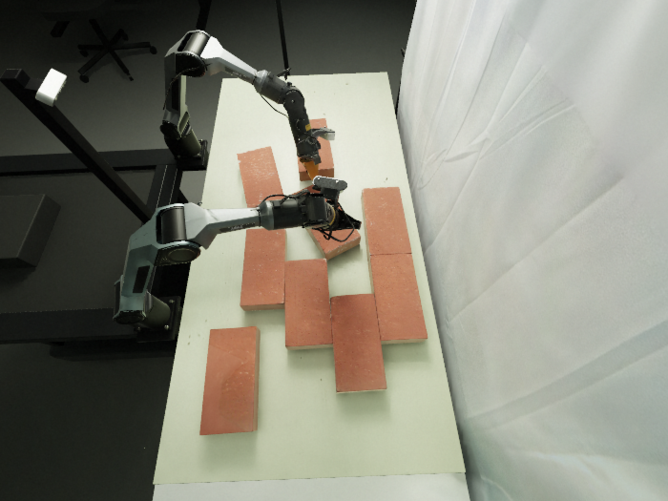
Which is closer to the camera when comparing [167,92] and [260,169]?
[167,92]

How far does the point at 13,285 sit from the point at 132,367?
0.751m

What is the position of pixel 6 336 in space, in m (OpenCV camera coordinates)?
(-0.889, 0.232, 0.815)

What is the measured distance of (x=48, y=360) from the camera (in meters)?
1.499

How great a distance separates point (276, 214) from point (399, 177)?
630 millimetres

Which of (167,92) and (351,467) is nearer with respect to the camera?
(351,467)

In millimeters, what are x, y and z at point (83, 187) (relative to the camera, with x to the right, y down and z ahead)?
(-881, -222, 1070)

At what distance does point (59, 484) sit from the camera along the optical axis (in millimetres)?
1274

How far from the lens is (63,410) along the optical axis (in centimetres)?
139.9

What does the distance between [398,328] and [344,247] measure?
0.277 m

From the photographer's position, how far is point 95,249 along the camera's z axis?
95.9cm

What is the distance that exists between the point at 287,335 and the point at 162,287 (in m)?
0.704

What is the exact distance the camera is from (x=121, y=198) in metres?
0.805

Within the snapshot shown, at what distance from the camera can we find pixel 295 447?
71.5cm

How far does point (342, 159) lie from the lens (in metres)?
1.115

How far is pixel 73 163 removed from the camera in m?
1.093

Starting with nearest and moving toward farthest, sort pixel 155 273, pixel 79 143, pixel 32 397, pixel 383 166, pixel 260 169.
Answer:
pixel 79 143 < pixel 155 273 < pixel 260 169 < pixel 383 166 < pixel 32 397
